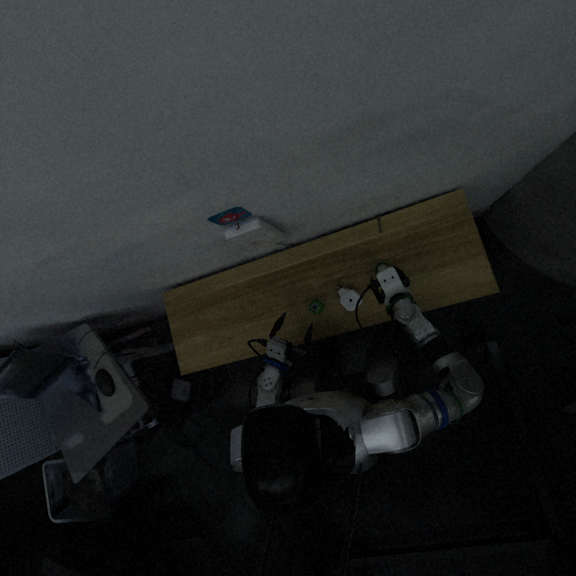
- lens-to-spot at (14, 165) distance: 36.3 cm
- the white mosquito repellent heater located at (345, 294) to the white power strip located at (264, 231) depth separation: 21.9 cm
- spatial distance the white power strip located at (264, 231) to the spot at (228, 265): 41.2 cm
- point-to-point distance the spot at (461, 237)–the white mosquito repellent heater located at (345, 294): 35.2 cm
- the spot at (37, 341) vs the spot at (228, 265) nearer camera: the spot at (228, 265)
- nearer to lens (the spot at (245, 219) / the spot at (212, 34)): the spot at (212, 34)
